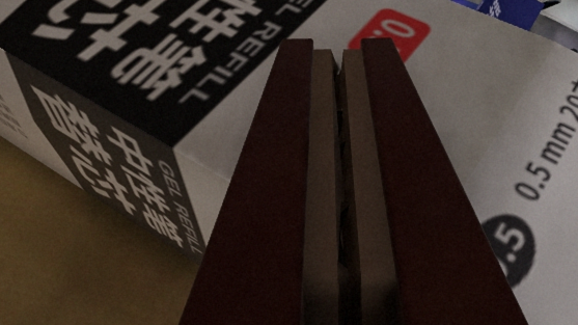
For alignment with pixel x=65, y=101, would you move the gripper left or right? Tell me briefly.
Confirmed: left.
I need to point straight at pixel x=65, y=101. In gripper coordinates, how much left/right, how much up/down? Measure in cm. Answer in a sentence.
Move the gripper 4.6 centimetres to the left and 1.0 centimetres down.
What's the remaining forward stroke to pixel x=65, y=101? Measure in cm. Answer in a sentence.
That'd be 3.3 centimetres.
